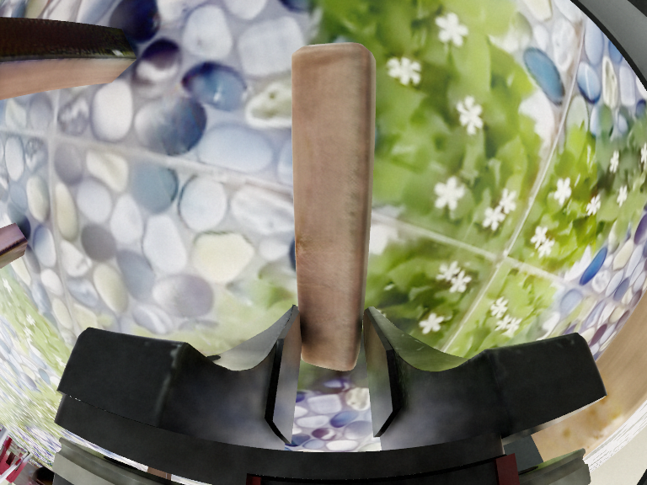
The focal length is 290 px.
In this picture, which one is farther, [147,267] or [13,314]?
[13,314]

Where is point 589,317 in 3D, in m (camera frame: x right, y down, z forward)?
(0.361, 0.102, 0.260)

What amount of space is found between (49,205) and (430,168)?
0.326m

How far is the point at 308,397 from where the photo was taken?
280 millimetres

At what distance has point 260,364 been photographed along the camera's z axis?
0.228 feet

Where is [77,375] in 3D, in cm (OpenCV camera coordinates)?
(-3.4, 1.8, 2.6)

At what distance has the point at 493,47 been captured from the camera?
140 mm

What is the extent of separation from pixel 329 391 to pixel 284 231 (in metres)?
0.186

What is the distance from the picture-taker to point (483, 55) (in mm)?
143

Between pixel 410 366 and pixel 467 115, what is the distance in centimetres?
16.9

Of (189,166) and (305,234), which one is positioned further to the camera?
(189,166)

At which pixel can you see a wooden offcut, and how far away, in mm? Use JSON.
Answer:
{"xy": [324, 151], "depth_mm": 98}

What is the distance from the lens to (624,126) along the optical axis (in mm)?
154

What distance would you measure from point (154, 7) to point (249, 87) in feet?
0.320

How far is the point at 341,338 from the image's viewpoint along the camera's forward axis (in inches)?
5.02

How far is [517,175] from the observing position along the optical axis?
180 millimetres

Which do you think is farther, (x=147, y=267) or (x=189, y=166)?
(x=147, y=267)

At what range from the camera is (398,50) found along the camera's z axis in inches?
5.72
